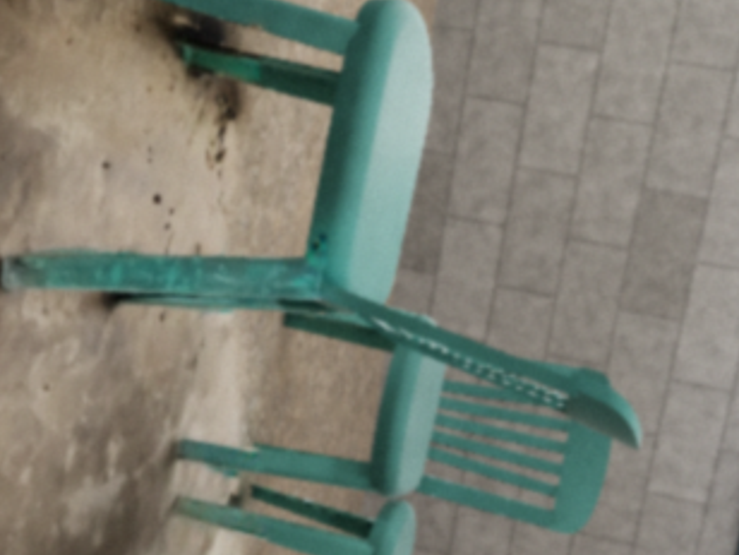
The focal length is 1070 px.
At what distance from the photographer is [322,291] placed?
1247mm

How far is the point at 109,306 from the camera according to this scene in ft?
5.310

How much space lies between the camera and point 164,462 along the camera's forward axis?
195.1cm

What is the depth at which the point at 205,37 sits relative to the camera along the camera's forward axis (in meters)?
1.731

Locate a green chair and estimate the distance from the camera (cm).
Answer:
[373,227], 134.5 cm

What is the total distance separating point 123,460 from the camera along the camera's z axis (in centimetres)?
178.6

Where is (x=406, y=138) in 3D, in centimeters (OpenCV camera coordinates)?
(5.1, -18.8, 144.0)

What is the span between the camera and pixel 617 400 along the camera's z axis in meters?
1.156

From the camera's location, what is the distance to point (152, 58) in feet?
5.175

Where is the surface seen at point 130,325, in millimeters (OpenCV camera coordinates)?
(-377, 76, 1704)

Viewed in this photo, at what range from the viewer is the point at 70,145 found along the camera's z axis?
1.419m
